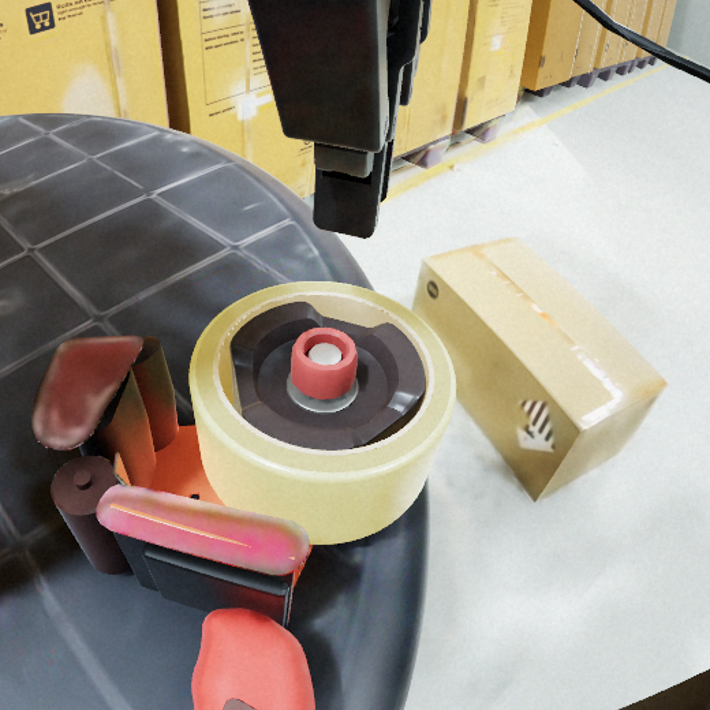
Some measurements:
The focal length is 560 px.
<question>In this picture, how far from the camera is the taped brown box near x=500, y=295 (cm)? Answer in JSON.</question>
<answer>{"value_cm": 113}</answer>
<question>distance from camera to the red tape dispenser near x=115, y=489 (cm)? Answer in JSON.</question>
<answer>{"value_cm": 16}</answer>
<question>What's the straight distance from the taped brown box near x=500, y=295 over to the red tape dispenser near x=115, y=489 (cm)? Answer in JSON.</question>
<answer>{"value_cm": 105}</answer>
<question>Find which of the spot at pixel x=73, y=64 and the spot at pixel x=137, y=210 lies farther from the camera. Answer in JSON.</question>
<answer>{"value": "spot at pixel x=73, y=64"}</answer>
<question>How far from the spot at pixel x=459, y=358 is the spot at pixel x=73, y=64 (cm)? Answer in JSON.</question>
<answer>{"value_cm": 91}</answer>
